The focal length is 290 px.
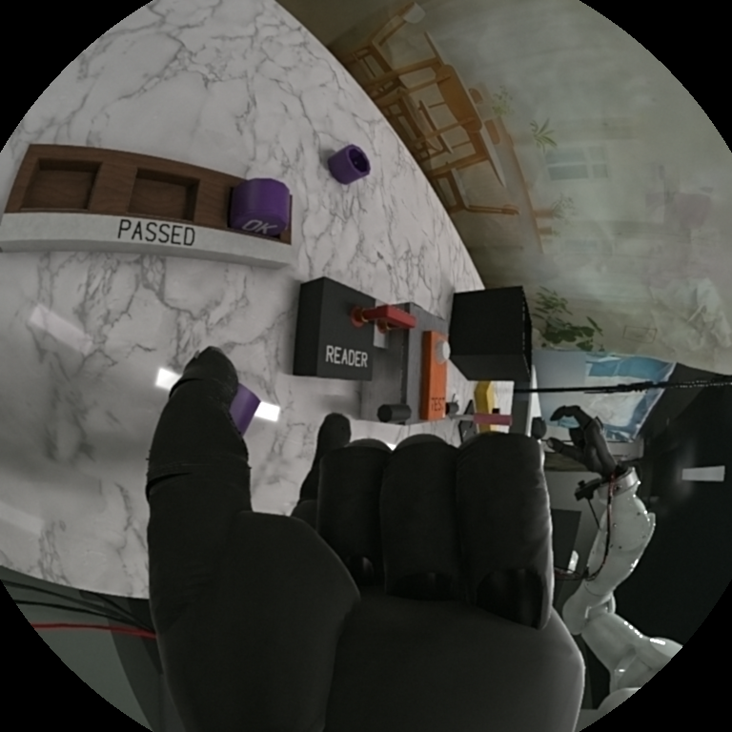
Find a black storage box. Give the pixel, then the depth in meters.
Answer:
(503, 338), 0.463 meters

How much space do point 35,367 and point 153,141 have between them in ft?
0.60

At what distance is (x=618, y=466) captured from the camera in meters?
0.35

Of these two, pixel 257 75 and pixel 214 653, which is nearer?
pixel 214 653

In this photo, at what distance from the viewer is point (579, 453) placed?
38.7 cm

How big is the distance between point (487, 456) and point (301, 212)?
0.937 feet

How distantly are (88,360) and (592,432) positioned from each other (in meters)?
0.61

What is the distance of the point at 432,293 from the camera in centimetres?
48.5

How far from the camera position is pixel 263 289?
23.1cm

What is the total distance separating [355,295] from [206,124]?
0.22 meters

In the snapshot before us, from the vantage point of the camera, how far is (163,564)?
0.03m

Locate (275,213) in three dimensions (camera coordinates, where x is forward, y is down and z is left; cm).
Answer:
(17.7, -10.5, 6.2)

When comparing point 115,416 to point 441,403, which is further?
point 441,403

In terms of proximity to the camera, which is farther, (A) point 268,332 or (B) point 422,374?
(B) point 422,374

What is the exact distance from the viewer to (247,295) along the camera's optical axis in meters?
0.22

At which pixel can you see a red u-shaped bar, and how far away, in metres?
[389,317], 0.252 metres

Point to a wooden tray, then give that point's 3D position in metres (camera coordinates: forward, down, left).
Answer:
[177,211], at (0.157, -0.110, 0.134)

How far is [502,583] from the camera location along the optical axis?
3.3 centimetres

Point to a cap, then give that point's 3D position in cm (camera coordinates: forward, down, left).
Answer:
[256,204], at (16.9, -11.0, 7.5)

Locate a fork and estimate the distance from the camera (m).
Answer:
[504,422], 0.466 m

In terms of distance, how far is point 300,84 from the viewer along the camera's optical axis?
23.9cm

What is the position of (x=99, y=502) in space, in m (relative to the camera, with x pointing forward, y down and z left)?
(0.119, 0.089, 0.174)
